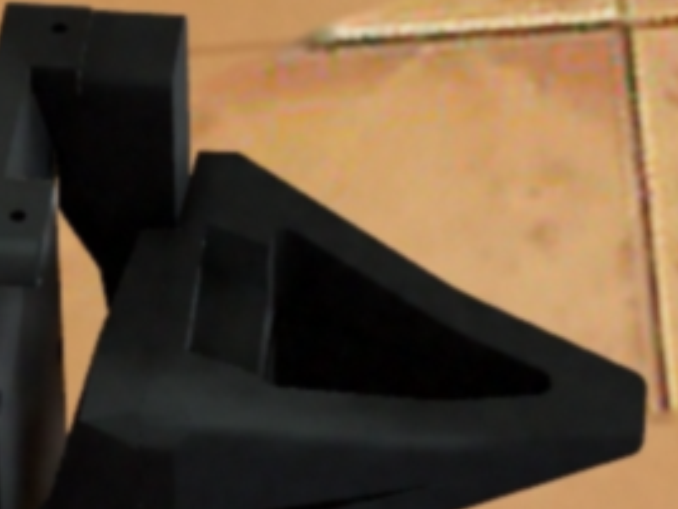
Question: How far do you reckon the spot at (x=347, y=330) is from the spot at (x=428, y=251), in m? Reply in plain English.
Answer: Estimated: 1.07 m.

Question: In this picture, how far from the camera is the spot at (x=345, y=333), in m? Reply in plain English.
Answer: Close to 0.70 m.

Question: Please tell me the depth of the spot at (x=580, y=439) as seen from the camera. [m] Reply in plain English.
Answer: 0.68 m from the camera.

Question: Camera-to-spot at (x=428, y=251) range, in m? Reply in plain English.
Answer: It's about 1.77 m away.

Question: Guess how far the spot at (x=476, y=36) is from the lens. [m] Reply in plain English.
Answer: It's roughly 1.81 m from the lens.

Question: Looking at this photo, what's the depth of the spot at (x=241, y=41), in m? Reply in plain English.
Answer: Estimated at 1.81 m.

